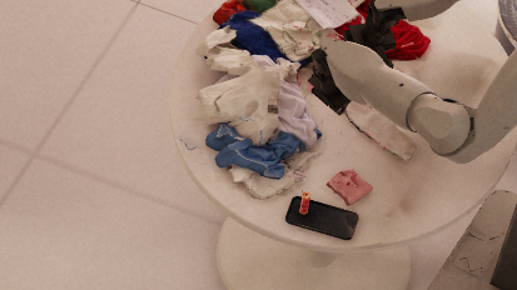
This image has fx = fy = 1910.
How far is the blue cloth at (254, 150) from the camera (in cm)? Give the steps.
Physical span ≈ 19.5 cm
Endpoints: (205, 141), (287, 157)
Apparent span = √((287 - 205)² + (157 - 141)²) = 84 px
Depth = focal length × physical span / apparent span = 1910 × 19.5 / 84 = 443.4 cm
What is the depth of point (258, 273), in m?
4.987
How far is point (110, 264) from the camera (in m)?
4.964
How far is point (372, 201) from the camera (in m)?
4.404
